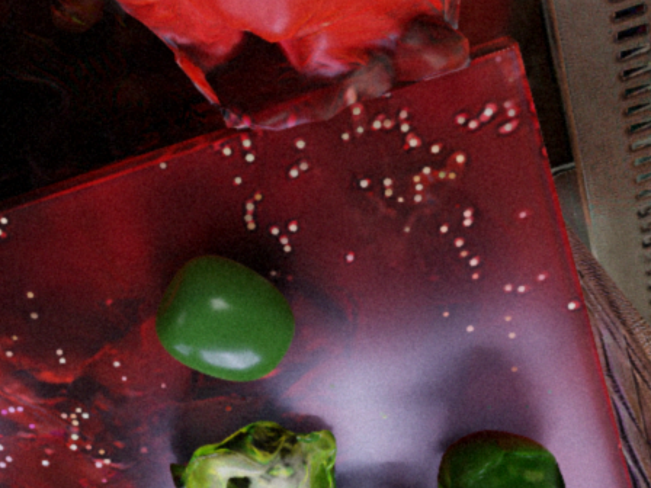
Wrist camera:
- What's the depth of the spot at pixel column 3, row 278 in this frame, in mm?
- 444 mm
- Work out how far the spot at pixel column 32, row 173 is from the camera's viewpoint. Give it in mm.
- 631 mm
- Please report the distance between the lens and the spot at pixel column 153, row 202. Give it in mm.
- 428 mm
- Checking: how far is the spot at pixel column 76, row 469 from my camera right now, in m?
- 0.508 m
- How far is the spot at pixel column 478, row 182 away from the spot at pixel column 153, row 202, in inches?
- 6.8 in
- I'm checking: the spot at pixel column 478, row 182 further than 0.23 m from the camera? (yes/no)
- Yes
